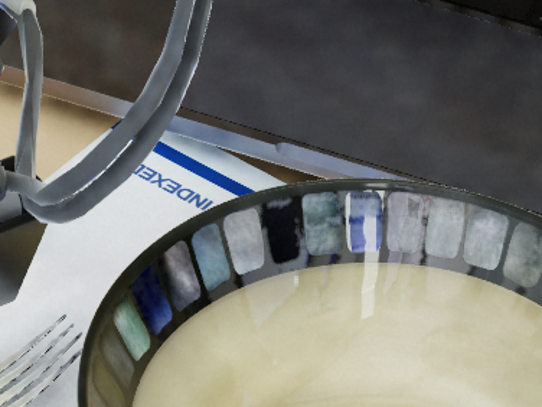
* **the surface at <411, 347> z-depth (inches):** 40.4
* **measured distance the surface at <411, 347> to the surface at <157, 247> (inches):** 3.8
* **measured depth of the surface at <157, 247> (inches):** 38.9
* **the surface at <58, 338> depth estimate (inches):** 40.0
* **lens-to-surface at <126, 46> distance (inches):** 44.8
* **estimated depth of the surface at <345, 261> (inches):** 40.3
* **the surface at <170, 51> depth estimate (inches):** 26.1
